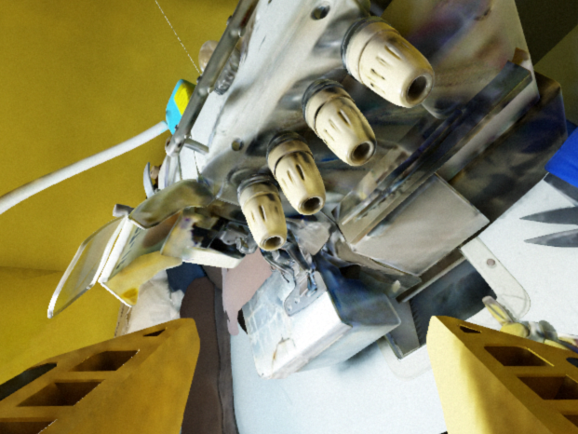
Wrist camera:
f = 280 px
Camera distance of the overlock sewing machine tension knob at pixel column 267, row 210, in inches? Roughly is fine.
5in from the camera.
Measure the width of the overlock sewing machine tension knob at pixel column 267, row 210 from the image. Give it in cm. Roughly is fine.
Something like 2cm.
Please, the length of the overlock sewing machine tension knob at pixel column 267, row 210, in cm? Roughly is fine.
4cm or so.
